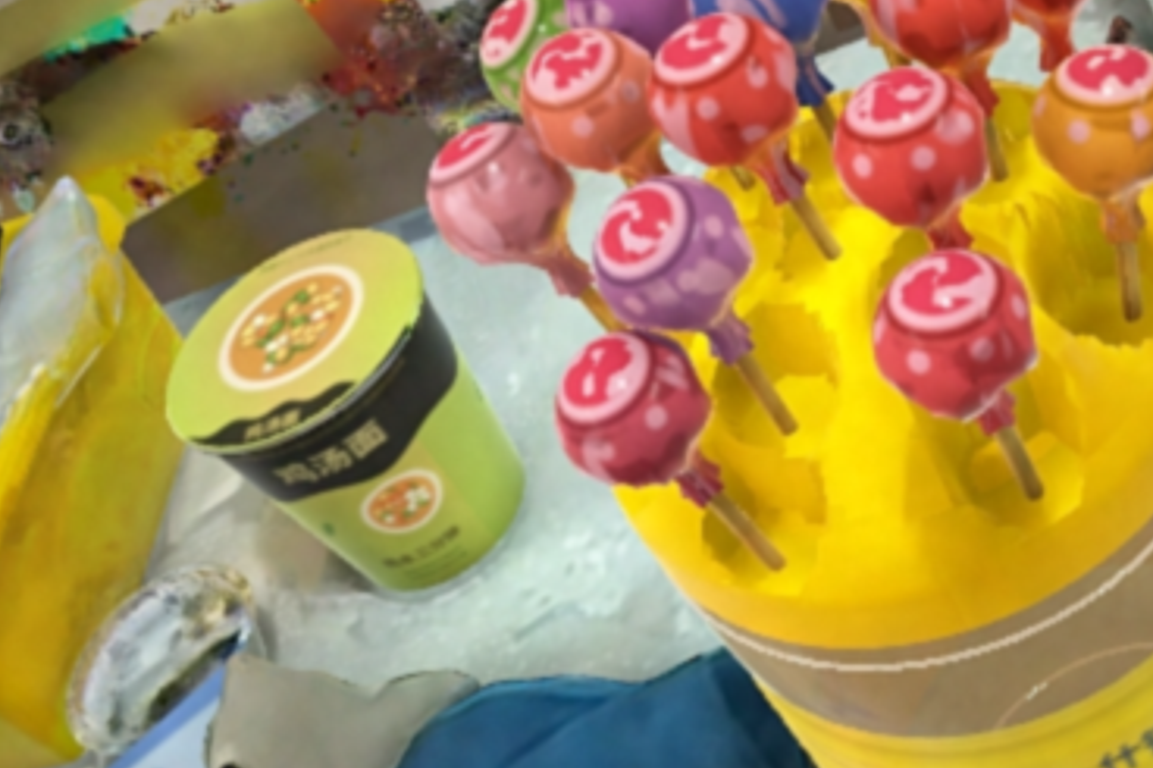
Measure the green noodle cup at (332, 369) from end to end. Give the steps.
Real size ~ 14.3 cm
Opposite edges: (226, 291), (517, 507)
Apparent size = sqrt((517 - 226)**2 + (507 - 291)**2) = 362 px
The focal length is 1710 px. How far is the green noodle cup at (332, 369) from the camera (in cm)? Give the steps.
Depth = focal length * real size / apparent size = 1710 * 14.3 / 362 = 67.5 cm
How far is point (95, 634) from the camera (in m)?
0.692
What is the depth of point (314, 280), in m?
0.657
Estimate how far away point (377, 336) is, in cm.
61.7
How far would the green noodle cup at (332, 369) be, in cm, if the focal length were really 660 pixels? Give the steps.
Depth = focal length * real size / apparent size = 660 * 14.3 / 362 = 26.1 cm
